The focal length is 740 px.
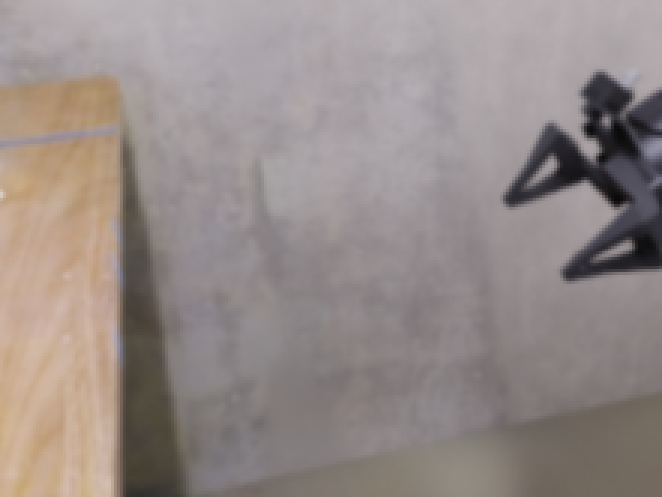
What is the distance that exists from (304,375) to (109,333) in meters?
0.908

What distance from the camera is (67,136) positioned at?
0.876 m

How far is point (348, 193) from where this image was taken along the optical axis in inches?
49.30

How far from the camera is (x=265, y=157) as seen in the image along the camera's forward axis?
46.74 inches

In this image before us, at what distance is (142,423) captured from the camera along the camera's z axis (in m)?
1.400

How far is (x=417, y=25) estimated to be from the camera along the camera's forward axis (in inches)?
44.54

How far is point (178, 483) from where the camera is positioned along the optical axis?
149.4 cm

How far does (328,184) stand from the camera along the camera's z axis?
123.5 cm

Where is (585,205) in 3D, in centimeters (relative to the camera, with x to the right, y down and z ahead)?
(48.1, -8.4, 137.3)

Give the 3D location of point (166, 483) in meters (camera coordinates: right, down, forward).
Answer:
(-0.322, 0.460, 1.487)

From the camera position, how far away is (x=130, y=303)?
1268 millimetres

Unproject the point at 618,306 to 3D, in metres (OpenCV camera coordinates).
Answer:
(0.600, 0.120, 1.521)

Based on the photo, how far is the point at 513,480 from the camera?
4.908 feet
